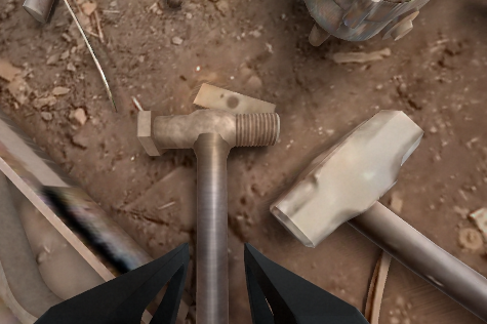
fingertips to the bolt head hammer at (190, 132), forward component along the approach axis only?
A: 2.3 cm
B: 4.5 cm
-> A: 2.3 cm
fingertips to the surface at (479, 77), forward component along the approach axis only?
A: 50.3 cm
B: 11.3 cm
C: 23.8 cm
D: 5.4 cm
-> D: 5.4 cm
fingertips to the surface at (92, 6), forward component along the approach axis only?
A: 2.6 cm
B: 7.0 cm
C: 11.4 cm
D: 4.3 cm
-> C: 11.4 cm
